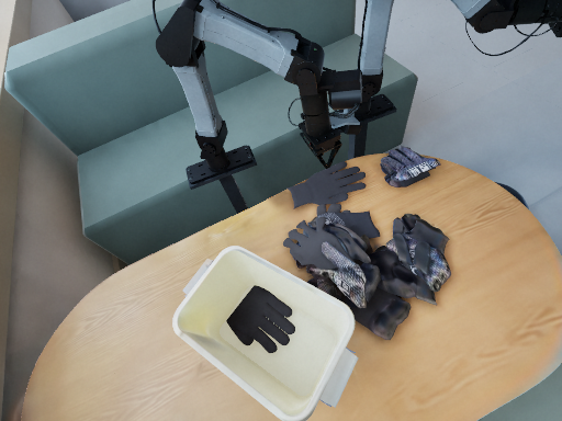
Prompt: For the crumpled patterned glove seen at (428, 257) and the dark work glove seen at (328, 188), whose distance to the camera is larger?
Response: The dark work glove.

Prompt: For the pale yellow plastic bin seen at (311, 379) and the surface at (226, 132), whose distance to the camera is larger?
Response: The surface at (226, 132).

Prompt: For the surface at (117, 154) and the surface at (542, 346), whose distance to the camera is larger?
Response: The surface at (117, 154).

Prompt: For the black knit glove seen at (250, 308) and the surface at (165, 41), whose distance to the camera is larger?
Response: The black knit glove seen at (250, 308).

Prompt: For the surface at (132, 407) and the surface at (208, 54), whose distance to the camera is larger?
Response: The surface at (208, 54).

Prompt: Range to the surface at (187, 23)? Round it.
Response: ~50 cm.

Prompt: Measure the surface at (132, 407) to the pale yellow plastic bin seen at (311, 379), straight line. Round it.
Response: ~36 cm.

